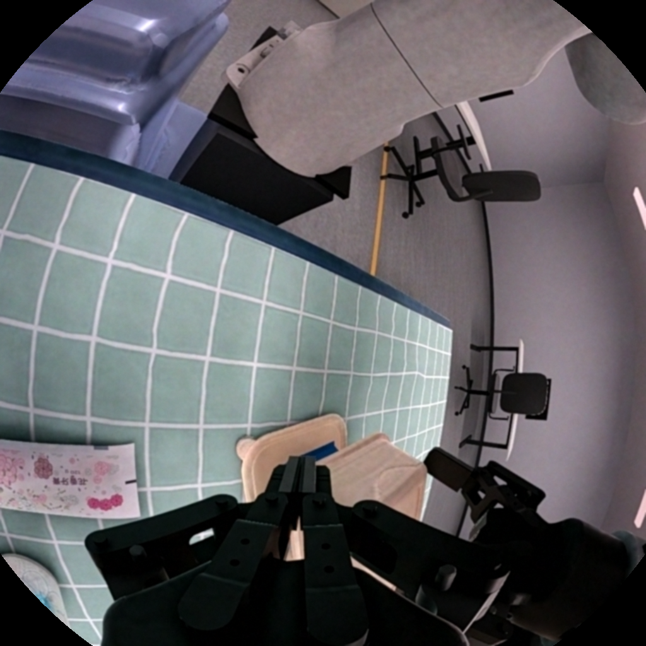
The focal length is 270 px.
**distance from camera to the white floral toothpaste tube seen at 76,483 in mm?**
89 millimeters

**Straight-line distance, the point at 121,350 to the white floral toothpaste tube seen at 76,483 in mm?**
87 millimeters

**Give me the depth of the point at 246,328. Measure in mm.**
198 millimeters

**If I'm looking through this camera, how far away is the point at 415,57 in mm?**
107 millimeters

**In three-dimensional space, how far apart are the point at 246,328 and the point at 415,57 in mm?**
226 millimeters

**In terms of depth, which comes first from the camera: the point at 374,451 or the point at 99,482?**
the point at 99,482

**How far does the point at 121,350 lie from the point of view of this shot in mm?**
132 millimeters

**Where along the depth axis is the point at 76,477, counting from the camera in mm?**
91 millimeters

